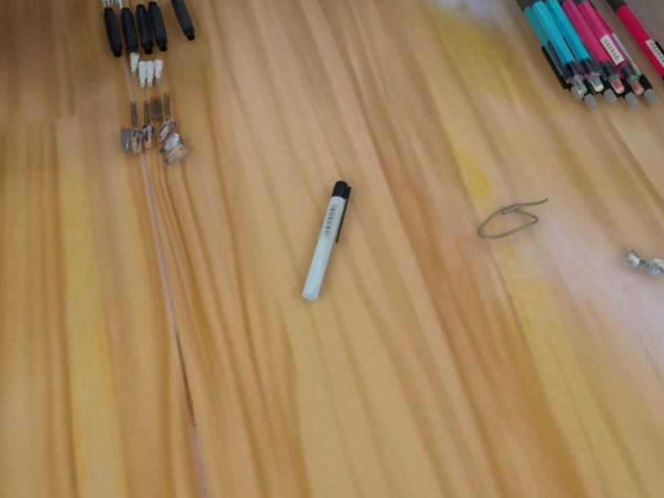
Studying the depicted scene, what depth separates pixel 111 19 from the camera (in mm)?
477

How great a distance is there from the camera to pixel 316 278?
1.234ft

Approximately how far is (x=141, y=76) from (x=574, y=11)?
0.329m

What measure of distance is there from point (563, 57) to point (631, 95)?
0.055 m

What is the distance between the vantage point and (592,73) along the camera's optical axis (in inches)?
17.61

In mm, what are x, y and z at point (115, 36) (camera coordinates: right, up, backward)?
(-163, 159, -469)

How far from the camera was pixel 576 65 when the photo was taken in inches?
17.58

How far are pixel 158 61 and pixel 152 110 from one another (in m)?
0.044

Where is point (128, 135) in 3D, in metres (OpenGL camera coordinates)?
(-0.139, 0.078, -0.429)

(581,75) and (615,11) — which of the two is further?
(615,11)

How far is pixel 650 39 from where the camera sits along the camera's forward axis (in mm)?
469

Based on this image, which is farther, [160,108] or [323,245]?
[160,108]

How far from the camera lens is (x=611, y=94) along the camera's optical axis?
44.5 cm

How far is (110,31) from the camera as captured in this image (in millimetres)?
471

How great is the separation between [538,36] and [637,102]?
0.090 m

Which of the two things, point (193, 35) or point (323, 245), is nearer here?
point (323, 245)

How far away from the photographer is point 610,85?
44.7 centimetres
